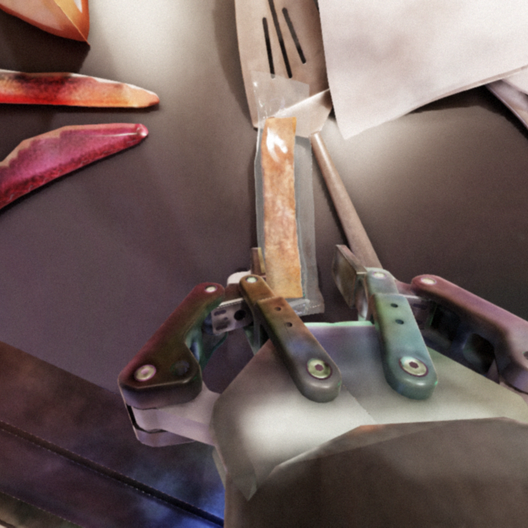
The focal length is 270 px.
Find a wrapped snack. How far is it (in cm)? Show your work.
Position in the image: (275, 130)
Edge pixels: (255, 194), (312, 191)
Span in the image = √((312 - 255)² + (194 - 191)²) = 57 px
Physical span ≈ 3.7 cm
Distance = focal length × physical span / span in the image = 270 × 3.7 / 57 = 17.5 cm
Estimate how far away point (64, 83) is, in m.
0.176
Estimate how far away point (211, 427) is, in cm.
7.0
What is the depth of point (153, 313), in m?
0.193
